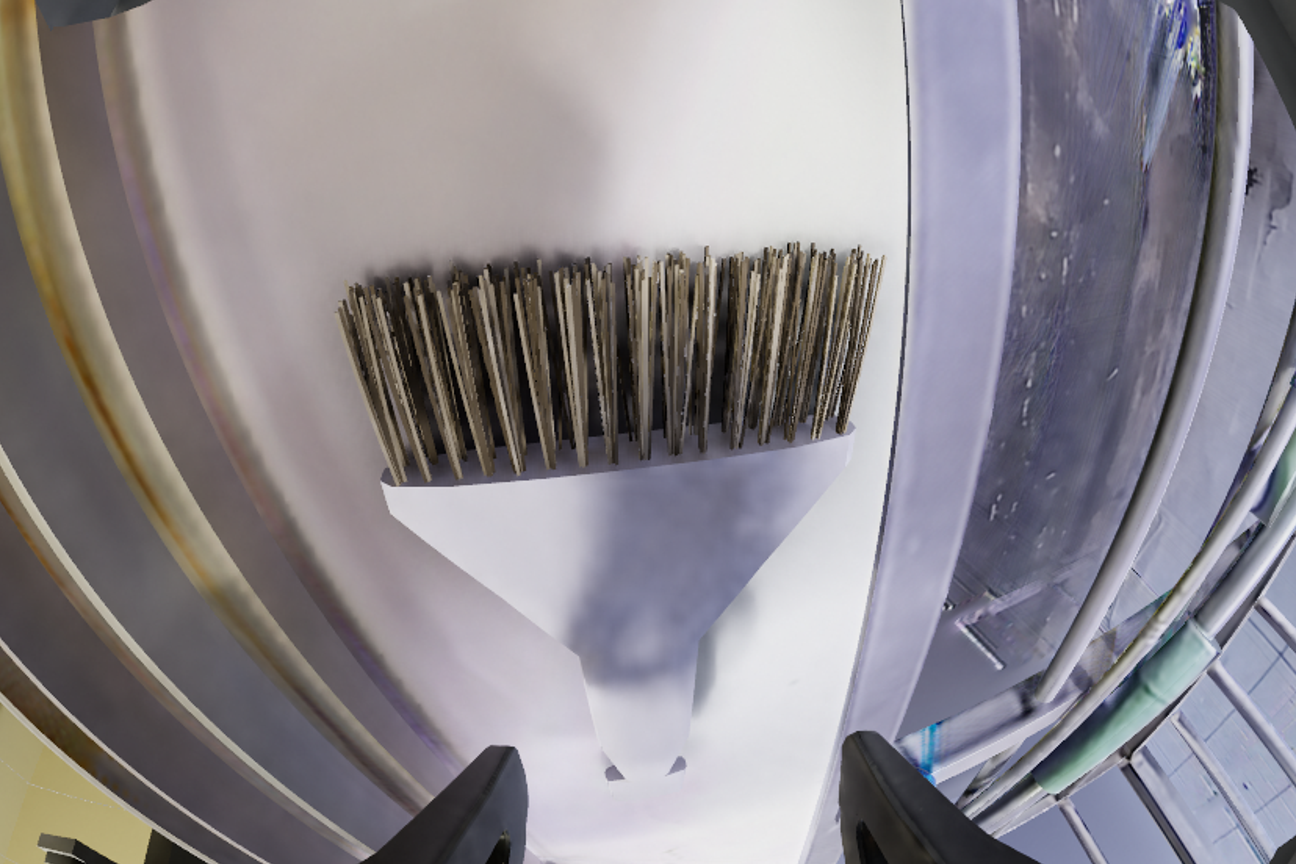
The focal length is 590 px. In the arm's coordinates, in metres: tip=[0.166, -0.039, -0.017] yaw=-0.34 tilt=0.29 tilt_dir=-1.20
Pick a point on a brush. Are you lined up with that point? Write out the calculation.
Brush: pixel (647, 578)
Spot straight below the gripper: (656, 667)
Gap right in the image ≈ -0.001 m
Gap up in the image ≈ 0.024 m
Image right, in the arm's axes = (cos(yaw), sin(yaw)) = (cos(-0.34), sin(-0.34)) = (0.943, -0.333)
Image up, in the arm's axes = (-sin(yaw), cos(yaw)) = (0.333, 0.943)
Move = gap right * image right + gap up * image up = -0.001 * (0.943, -0.333) + 0.024 * (0.333, 0.943) = (0.007, 0.023) m
Goal = tip + move = (0.166, -0.039) + (0.007, 0.023) = (0.173, -0.016) m
Distance to move = sqrt(0.007^2 + 0.023^2) = 0.024 m
Lined up (within 0.02 m)? 0.024 >= 0.02, so no
